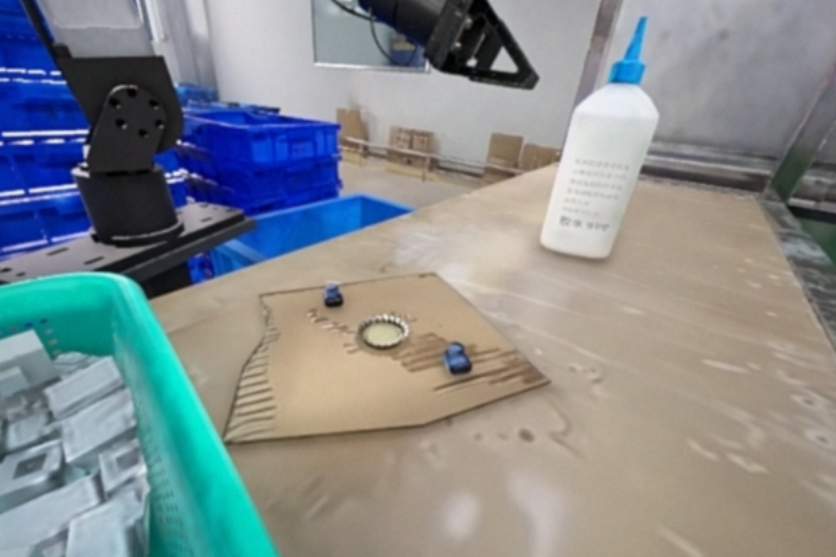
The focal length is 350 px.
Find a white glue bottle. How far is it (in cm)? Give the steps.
Position in the image: (584, 176)
Opposite edges: (562, 155), (635, 182)
Size in the image = √((635 - 562)² + (182 - 155)²) = 78 px
True size ≈ 7.1 cm
Depth = focal length × true size / size in the image = 350 × 7.1 / 78 = 31.9 cm
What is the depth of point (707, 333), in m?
0.258
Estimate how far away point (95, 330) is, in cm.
16.7
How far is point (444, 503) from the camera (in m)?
0.139
